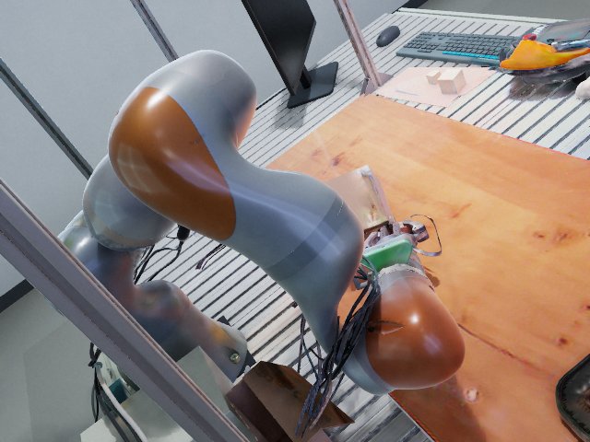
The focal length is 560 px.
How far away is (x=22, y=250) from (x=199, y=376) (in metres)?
0.567

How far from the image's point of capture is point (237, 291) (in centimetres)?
128.8

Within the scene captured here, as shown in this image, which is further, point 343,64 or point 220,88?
point 343,64

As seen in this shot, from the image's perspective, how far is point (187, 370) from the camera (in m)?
0.924

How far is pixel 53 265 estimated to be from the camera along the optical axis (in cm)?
39.1

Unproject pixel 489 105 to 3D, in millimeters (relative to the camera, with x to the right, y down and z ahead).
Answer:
(480, -286, 1386)

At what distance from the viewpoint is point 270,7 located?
165.9cm

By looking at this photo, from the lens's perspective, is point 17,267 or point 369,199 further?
point 369,199

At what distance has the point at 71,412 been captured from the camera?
242.9 centimetres

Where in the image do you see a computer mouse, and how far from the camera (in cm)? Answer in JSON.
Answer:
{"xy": [385, 40], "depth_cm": 190.7}

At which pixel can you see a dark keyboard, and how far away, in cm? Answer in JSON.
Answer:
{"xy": [468, 48], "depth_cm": 160.7}

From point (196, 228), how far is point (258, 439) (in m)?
0.330

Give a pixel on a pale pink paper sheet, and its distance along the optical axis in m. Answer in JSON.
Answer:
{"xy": [430, 94], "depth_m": 1.546}

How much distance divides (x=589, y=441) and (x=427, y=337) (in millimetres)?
258

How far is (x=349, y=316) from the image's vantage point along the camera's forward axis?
732mm

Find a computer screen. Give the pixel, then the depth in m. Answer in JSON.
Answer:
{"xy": [287, 40], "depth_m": 1.723}

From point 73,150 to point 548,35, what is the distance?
1213mm

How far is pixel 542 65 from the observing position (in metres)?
1.253

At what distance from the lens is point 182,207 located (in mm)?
604

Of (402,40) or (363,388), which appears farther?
(402,40)

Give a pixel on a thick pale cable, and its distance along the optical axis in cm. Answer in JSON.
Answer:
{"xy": [123, 412], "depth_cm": 86.4}

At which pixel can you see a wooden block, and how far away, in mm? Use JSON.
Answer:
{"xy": [445, 82], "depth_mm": 1476}

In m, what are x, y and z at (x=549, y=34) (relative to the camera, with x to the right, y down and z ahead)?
(0.609, -0.446, 1.340)
